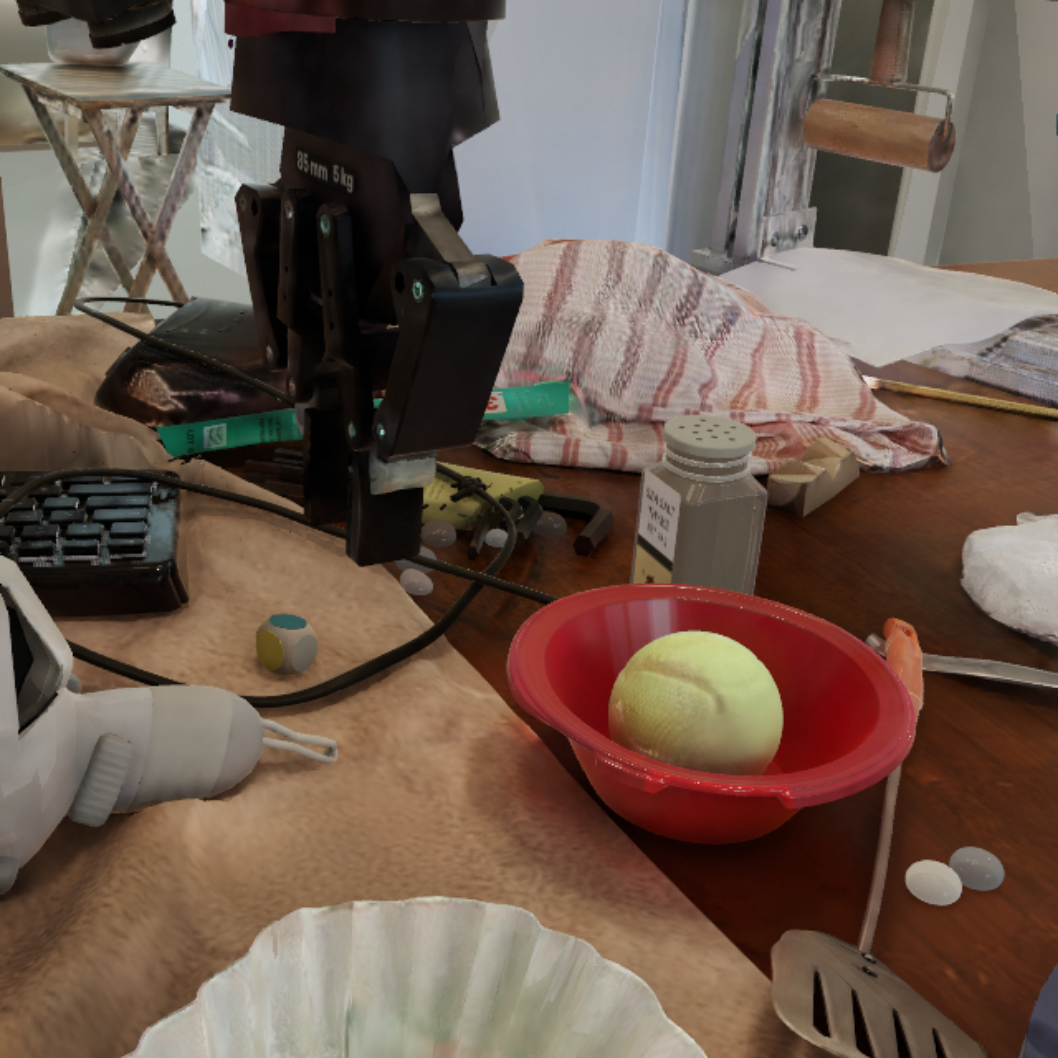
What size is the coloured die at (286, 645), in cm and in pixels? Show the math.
Physical size ≈ 2.5 cm
Endpoints: (286, 613), (286, 674)
Size in pixels = 674 - 613 = 61 px
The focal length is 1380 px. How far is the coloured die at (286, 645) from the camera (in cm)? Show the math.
Distance = focal length · physical size / size in pixels = 1380 · 2.5 / 61 = 56.6 cm
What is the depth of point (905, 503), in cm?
78.8
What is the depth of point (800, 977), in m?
0.394
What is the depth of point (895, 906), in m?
0.469
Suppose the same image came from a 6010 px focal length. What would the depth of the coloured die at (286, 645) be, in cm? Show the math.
Distance = focal length · physical size / size in pixels = 6010 · 2.5 / 61 = 246.3 cm
